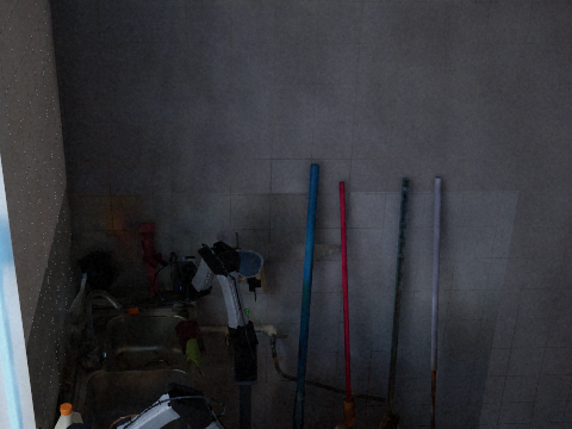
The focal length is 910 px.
Q: Is it more than 2.7 metres from the camera to the blue mop handle at (310, 234)?
a) Yes b) No
A: a
Q: Camera-to-long red utensil at (149, 228) range?
a) 5.54 metres b) 3.43 metres
A: b
Q: How far are the long red utensil at (149, 228) and the red broom handle at (349, 404) from each other?
a) 1.69 metres b) 1.08 metres c) 0.70 metres
A: b
Q: Tell me which of the point at (559, 31) and the red broom handle at (349, 404) is more distant from the lens.
a) the red broom handle at (349, 404) b) the point at (559, 31)
A: a
